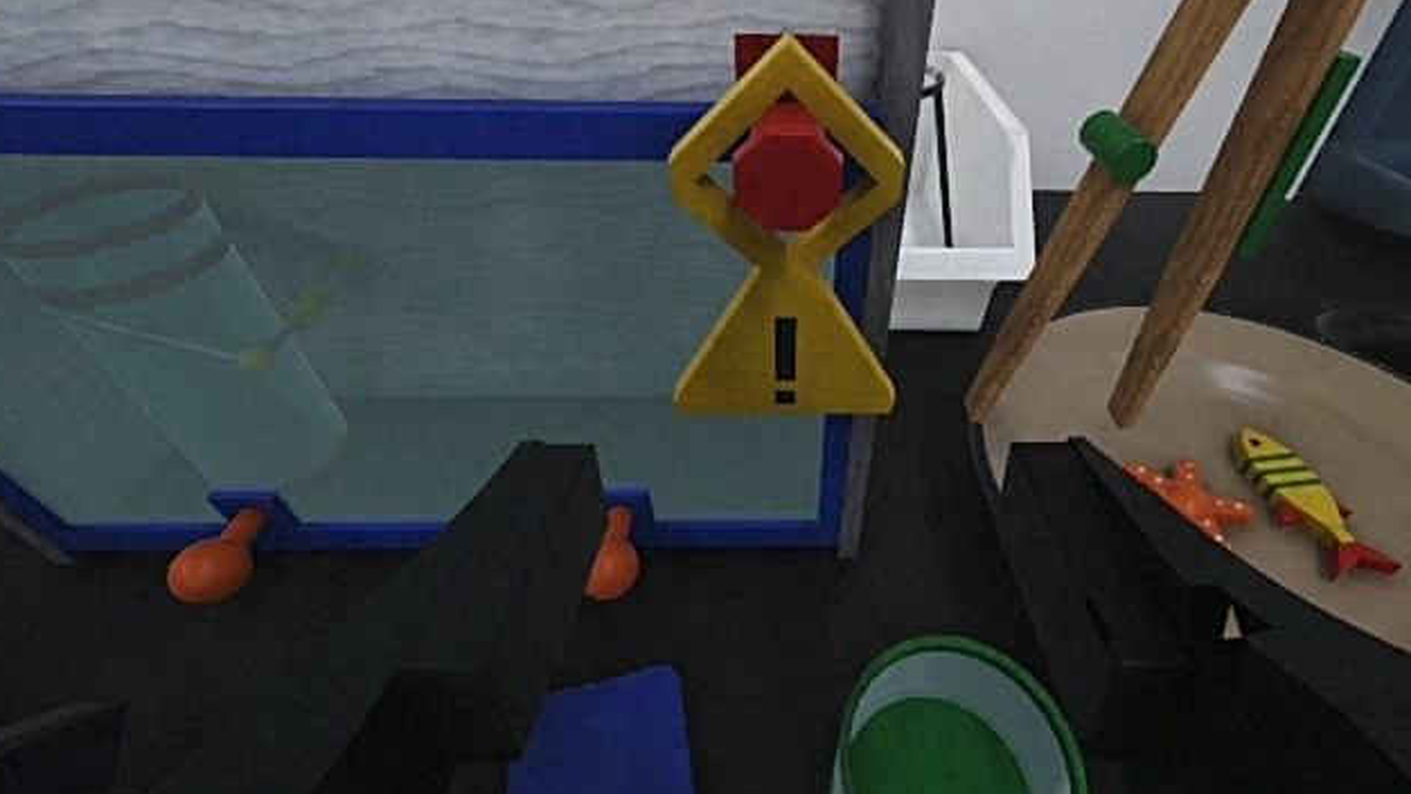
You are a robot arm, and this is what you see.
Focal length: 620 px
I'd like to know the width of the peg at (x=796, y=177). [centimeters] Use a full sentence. The peg at (x=796, y=177) has a width of 1.9 cm.
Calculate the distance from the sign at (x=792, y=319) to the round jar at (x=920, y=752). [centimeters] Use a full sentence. The Euclidean distance from the sign at (x=792, y=319) to the round jar at (x=920, y=752) measures 15.5 cm.
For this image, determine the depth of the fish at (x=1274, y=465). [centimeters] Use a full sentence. The camera depth at the fish at (x=1274, y=465) is 26.1 cm.
